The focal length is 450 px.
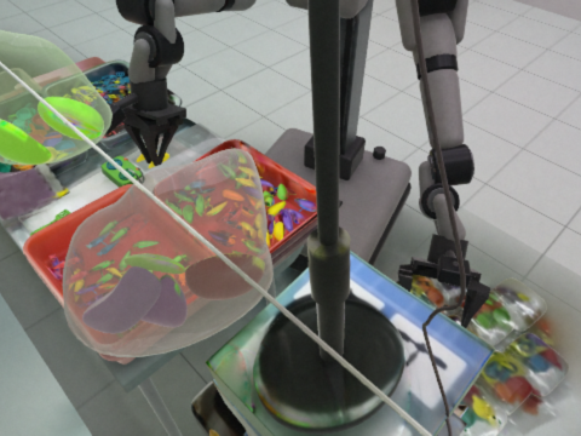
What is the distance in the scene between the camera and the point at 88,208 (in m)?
0.756

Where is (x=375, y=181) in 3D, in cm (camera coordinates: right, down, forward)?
(26.6, -11.5, 139.3)

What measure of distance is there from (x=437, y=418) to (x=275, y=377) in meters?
0.140

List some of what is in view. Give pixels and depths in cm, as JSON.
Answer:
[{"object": "purple cloth", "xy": [38, 179], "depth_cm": 85.3}, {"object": "packed toy bag", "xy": [546, 359], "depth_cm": 114.3}]

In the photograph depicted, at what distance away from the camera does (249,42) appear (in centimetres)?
243.2

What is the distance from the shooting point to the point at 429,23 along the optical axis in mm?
702

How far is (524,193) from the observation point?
163.2 cm

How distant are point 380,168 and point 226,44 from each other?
55.50 inches

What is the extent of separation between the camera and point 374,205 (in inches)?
52.01

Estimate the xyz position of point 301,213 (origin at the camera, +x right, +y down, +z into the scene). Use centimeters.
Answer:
(2.1, -0.8, 79.9)

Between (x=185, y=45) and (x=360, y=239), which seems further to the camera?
(x=185, y=45)

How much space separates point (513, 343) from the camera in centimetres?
118.9

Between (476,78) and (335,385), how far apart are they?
7.105ft

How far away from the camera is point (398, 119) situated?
1.948m

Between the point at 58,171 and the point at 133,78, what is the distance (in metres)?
0.347

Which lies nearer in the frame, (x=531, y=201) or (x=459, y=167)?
(x=459, y=167)

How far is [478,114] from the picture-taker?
6.471 ft

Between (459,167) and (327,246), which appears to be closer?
(327,246)
